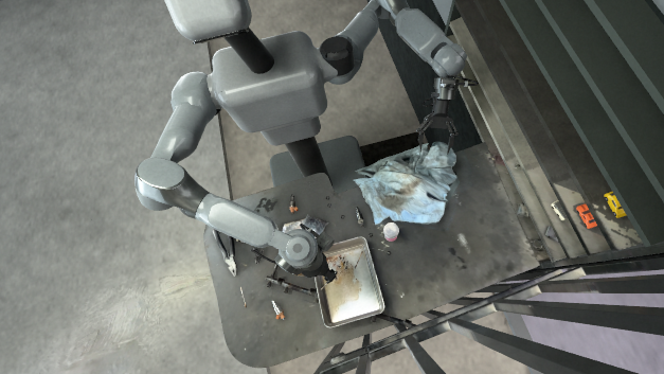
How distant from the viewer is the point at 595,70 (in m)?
0.693

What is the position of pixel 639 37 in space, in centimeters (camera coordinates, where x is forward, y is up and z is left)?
(59.3, 28.0, -57.6)

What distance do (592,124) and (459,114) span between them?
93.0 centimetres

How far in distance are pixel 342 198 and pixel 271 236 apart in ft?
1.730

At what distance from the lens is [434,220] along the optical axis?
1186 millimetres

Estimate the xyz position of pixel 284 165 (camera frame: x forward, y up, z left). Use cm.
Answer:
(210.7, 12.8, 28.9)

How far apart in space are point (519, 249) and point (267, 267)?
0.902 meters

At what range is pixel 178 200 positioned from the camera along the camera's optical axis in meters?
0.791

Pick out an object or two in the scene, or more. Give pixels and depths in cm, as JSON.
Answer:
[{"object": "fuel rail", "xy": [279, 281], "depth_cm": 119.9}, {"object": "black handled pliers", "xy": [229, 263], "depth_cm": 124.8}, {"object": "light blue rag", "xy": [407, 179], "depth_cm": 120.1}]

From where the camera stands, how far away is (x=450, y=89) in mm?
1009

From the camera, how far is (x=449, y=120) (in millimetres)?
1063

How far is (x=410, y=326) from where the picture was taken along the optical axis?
1.096m

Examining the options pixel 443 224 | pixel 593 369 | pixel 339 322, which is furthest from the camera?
pixel 443 224

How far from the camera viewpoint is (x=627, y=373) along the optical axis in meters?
0.282

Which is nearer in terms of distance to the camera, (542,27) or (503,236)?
(542,27)

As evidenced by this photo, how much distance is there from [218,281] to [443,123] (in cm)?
95.4

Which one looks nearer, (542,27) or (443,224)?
(542,27)

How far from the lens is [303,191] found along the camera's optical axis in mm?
1316
